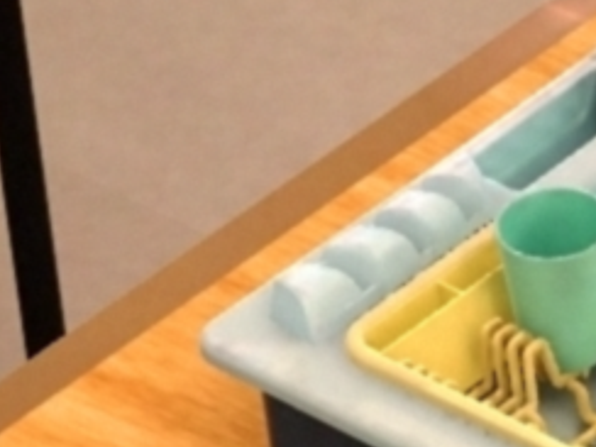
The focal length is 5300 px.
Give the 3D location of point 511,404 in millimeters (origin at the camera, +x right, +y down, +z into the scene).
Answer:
(91, 77, 2263)

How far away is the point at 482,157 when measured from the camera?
7.757ft

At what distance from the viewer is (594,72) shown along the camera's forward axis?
240.8cm

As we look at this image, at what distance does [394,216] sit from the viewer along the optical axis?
2.293 metres

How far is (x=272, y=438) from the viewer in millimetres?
2307

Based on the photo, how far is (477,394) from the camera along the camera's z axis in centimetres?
227.2

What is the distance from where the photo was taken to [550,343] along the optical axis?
2.264 m

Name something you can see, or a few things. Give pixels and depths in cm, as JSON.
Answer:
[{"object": "green cup", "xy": [545, 250], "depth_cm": 228.4}, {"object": "yellow dish rack", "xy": [436, 352], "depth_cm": 225.9}]

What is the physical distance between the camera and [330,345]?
225.3cm

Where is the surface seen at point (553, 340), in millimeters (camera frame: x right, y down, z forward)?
(109, 50, 2263)

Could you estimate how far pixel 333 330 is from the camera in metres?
2.260

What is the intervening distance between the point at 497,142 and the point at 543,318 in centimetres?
13.8
